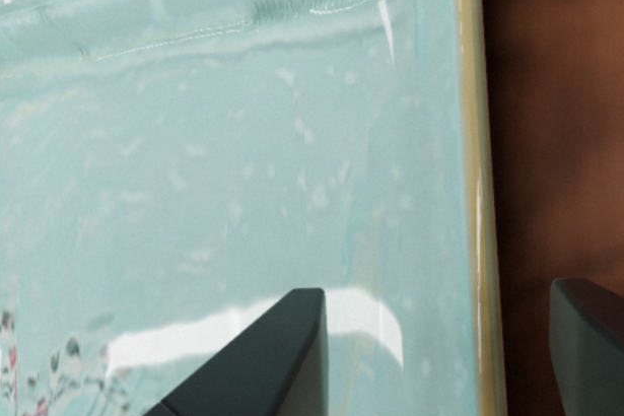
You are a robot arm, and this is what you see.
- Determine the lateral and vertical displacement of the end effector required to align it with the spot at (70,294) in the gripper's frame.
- Left by 7 centimetres, down by 3 centimetres.
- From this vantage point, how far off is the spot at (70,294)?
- 17 centimetres.
